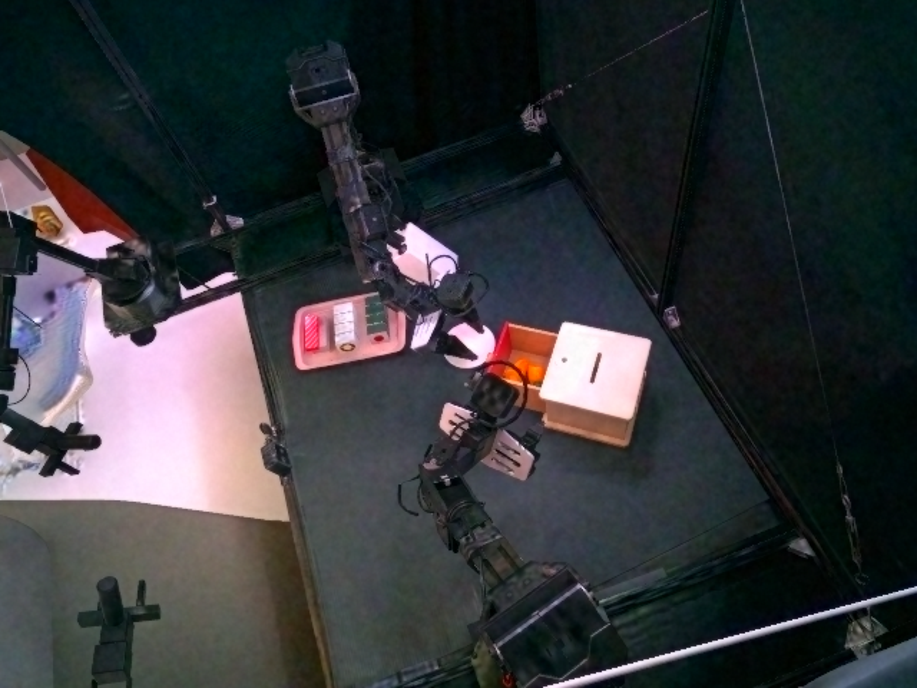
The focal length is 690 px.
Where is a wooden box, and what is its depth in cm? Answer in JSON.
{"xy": [575, 380], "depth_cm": 112.3}
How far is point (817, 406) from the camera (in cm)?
90.1
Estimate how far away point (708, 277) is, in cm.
107.0
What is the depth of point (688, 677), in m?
0.982
